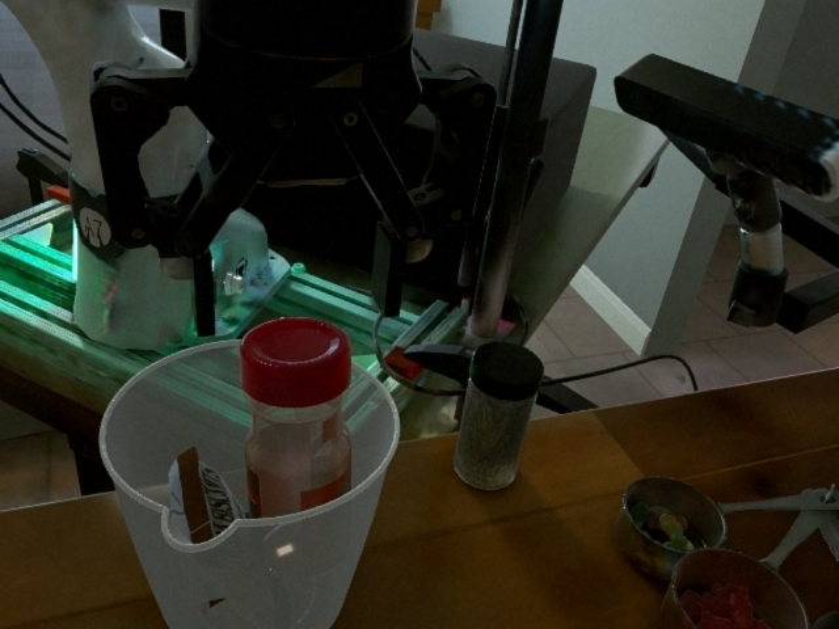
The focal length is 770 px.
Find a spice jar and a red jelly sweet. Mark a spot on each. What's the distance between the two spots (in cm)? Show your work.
Spice jar: pixel (497, 444), depth ≈ 48.0 cm
Red jelly sweet: pixel (720, 608), depth ≈ 43.4 cm
Difference in the image plane ≈ 14.8 cm
Depth difference = 48.0 - 43.4 = 4.6 cm
Distance = sqrt(difference in the image plane^2 + depth difference^2) = sqrt(14.8^2 + 4.6^2) = 15.5 cm
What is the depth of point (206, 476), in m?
0.416
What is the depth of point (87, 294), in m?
0.677
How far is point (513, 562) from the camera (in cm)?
45.6
